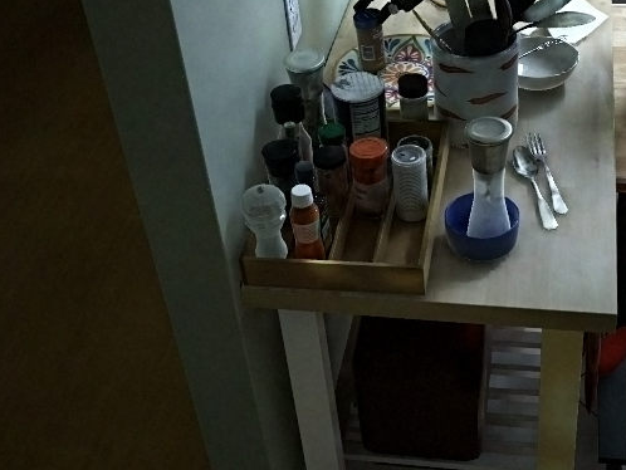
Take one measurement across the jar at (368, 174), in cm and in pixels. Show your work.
Real size ≈ 12.4 cm
Edge pixels: (367, 138), (370, 218)
Size in the image = √((370 - 367)² + (218 - 138)²) = 80 px
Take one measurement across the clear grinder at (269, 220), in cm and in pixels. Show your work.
Real size ≈ 5.4 cm
Edge pixels: (245, 221), (283, 220)
Size in the image = √((283 - 245)² + (221 - 220)²) = 38 px
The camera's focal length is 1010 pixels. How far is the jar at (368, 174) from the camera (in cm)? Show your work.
Depth = focal length · real size / size in the image = 1010 · 12.4 / 80 = 156.6 cm
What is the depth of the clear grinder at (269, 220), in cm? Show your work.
Depth = focal length · real size / size in the image = 1010 · 5.4 / 38 = 143.5 cm
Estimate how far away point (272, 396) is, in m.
1.68
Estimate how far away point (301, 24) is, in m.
1.75
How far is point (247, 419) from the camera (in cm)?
162.5
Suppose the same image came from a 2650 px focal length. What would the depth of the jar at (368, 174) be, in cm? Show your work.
Depth = focal length · real size / size in the image = 2650 · 12.4 / 80 = 410.8 cm
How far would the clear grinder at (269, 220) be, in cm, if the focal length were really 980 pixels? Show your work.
Depth = focal length · real size / size in the image = 980 · 5.4 / 38 = 139.3 cm
